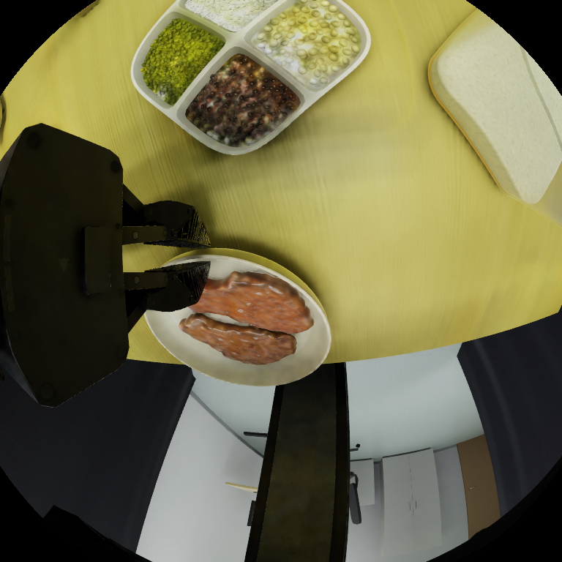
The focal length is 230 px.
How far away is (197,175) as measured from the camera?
0.18 m

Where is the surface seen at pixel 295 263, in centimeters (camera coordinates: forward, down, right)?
(22.4, -1.7, 1.4)

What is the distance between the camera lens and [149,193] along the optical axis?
0.648 feet

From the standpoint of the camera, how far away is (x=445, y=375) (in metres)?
1.41

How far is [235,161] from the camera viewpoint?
0.575 feet

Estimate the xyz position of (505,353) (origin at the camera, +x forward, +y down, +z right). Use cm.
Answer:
(71.4, 35.3, 109.8)

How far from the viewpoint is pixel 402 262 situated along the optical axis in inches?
8.18

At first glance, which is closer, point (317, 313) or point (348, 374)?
point (317, 313)

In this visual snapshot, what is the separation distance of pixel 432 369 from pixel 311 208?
1763 mm

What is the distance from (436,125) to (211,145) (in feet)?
0.61

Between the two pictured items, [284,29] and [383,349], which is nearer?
[284,29]

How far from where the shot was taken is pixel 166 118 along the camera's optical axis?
15.5cm

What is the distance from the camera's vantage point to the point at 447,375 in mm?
1402

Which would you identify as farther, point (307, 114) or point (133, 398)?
point (133, 398)

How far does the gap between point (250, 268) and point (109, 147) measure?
0.21 m

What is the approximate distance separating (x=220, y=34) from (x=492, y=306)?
0.42 metres

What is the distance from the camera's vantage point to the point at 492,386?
79.6 cm
